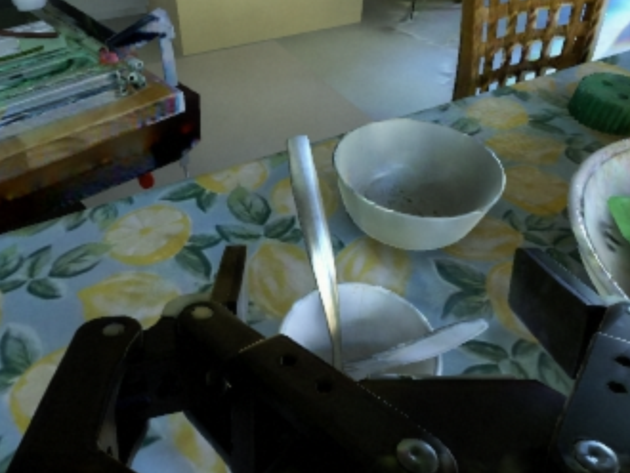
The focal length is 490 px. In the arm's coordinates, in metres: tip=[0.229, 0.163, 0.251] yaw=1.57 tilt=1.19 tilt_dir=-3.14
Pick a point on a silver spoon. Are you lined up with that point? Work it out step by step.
Silver spoon: at (315, 227)
Going straight down, the gripper lands at: (337, 466)
Error right in the image ≈ -0.012 m
Error up in the image ≈ 0.082 m
Image right, in the arm's axes = (cos(yaw), sin(yaw)) = (cos(1.57), sin(1.57)) = (0.001, 1.000)
Image up, in the arm's axes = (-sin(yaw), cos(yaw)) = (-1.000, 0.001)
Move = error right * image right + error up * image up = -0.012 * (0.001, 1.000) + 0.082 * (-1.000, 0.001) = (-0.082, -0.012) m
New position = tip + move = (0.229, 0.163) + (-0.082, -0.012) = (0.147, 0.151) m
Distance to move = sqrt((-0.082)^2 + (-0.012)^2) = 0.083 m
Lined up (within 0.02 m)? 0.083 >= 0.02, so no
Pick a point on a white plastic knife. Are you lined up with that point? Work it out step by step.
White plastic knife: at (461, 332)
Going straight down, the gripper lands at: (337, 466)
Error right in the image ≈ 0.049 m
Error up in the image ≈ 0.012 m
Image right, in the arm's axes = (cos(yaw), sin(yaw)) = (cos(1.57), sin(1.57)) = (0.001, 1.000)
Image up, in the arm's axes = (-sin(yaw), cos(yaw)) = (-1.000, 0.001)
Move = error right * image right + error up * image up = 0.049 * (0.001, 1.000) + 0.012 * (-1.000, 0.001) = (-0.012, 0.049) m
New position = tip + move = (0.229, 0.163) + (-0.012, 0.049) = (0.217, 0.212) m
Distance to move = sqrt((-0.012)^2 + 0.049^2) = 0.050 m
Lined up (within 0.02 m)? 0.050 >= 0.02, so no
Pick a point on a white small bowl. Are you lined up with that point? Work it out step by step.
White small bowl: at (378, 182)
Going straight down, the gripper lands at: (337, 466)
Error right in the image ≈ 0.066 m
Error up in the image ≈ 0.268 m
Image right, in the arm's axes = (cos(yaw), sin(yaw)) = (cos(1.57), sin(1.57)) = (0.001, 1.000)
Image up, in the arm's axes = (-sin(yaw), cos(yaw)) = (-1.000, 0.001)
Move = error right * image right + error up * image up = 0.066 * (0.001, 1.000) + 0.268 * (-1.000, 0.001) = (-0.268, 0.066) m
New position = tip + move = (0.229, 0.163) + (-0.268, 0.066) = (-0.039, 0.229) m
Distance to move = sqrt((-0.268)^2 + 0.066^2) = 0.276 m
Lined up (within 0.02 m)? 0.276 >= 0.02, so no
